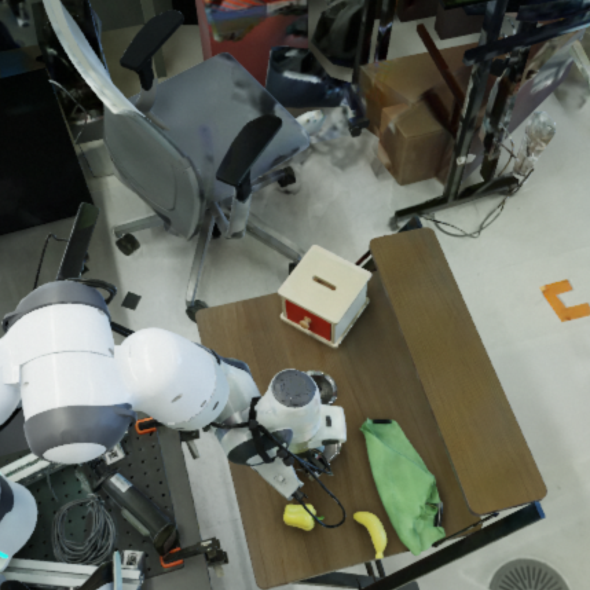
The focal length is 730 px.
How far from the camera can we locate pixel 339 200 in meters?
2.724

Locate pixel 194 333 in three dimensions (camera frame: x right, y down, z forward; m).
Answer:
(-0.331, 0.128, 2.425)

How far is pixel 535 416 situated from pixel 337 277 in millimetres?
1041

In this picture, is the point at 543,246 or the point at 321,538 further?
the point at 543,246

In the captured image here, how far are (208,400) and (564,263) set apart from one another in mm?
1963

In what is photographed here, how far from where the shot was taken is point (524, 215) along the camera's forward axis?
268.3 centimetres

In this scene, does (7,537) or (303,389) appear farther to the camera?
(7,537)

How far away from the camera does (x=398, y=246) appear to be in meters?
1.591

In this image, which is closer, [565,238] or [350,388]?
[350,388]

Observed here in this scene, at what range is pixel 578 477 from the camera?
215.2cm

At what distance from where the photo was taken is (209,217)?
245.4cm

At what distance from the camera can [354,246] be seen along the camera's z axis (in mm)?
2611

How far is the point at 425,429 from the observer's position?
1497mm

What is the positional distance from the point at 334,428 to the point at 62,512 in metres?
0.529

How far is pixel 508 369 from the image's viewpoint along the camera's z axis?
2348 millimetres

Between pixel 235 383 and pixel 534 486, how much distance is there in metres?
0.578

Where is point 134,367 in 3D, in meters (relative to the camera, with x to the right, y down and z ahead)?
(-0.188, 0.086, 0.857)
